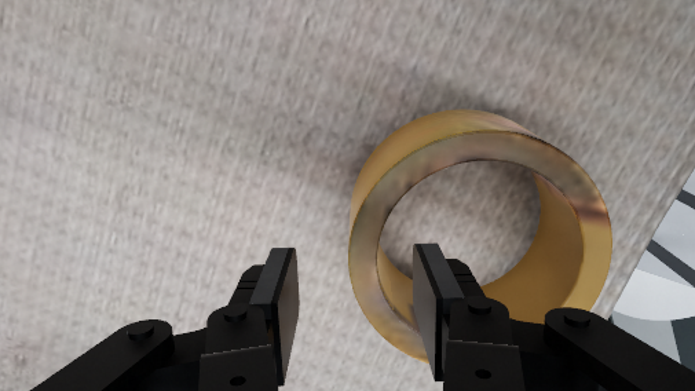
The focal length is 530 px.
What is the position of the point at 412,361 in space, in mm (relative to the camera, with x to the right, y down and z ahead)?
(32, 83, 262)

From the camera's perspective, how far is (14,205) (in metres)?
0.244

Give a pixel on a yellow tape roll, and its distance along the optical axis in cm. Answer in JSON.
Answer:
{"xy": [574, 256], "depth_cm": 19.9}

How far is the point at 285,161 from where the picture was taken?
0.233 m

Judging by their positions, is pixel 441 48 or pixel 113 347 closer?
pixel 113 347

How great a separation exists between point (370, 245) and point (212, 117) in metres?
0.092

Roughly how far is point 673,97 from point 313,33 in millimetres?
152

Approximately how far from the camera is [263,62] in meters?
0.220

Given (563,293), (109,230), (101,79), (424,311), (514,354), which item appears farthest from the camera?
(109,230)

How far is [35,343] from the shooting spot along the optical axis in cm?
26.6

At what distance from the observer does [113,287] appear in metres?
0.255

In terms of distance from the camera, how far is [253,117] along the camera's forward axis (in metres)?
0.227

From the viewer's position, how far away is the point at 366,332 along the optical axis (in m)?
0.258

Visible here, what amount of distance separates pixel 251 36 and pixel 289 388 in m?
0.174

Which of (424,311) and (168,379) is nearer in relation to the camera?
(168,379)

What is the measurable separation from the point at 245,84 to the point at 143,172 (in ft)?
0.204

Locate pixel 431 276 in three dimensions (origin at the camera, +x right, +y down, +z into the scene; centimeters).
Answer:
(2.1, 2.0, 13.0)

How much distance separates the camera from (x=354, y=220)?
191mm
